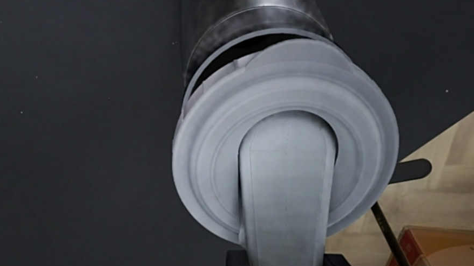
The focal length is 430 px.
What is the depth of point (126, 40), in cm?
40.2
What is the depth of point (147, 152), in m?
0.475
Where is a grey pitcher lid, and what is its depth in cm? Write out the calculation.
Location: (288, 160)
Edges: (215, 234), (357, 66)
Apparent size = sqrt((357 - 215)^2 + (234 - 66)^2) = 220 px
Real size: about 8.6 cm
Depth = focal length * real size / apparent size = 430 * 8.6 / 220 = 16.8 cm
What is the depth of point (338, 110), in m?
0.150
